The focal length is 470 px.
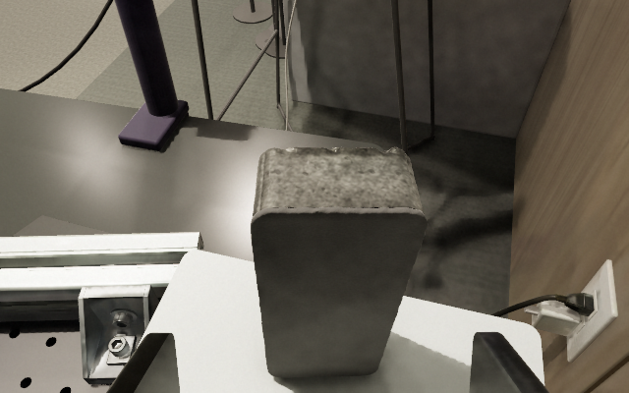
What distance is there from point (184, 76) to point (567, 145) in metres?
1.338

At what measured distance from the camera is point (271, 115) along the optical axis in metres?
1.597

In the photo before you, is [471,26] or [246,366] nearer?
[246,366]

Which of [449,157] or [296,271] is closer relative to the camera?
[296,271]

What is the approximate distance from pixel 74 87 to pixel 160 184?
158.5 cm

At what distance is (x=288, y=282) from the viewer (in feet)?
0.529

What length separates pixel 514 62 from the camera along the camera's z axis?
129.8cm

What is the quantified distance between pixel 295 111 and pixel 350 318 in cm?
146.5

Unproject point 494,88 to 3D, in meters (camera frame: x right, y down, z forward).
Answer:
(0.526, -0.314, 1.375)

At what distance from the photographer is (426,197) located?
1339mm

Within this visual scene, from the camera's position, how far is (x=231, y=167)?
404mm

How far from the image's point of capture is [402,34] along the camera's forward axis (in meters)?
1.336

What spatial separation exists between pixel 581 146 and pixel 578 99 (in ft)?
0.433

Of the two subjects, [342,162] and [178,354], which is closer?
[342,162]

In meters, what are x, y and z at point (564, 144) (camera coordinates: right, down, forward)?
(0.497, -0.102, 0.937)

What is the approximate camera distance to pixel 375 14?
131.4cm

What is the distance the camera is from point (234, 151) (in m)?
0.417
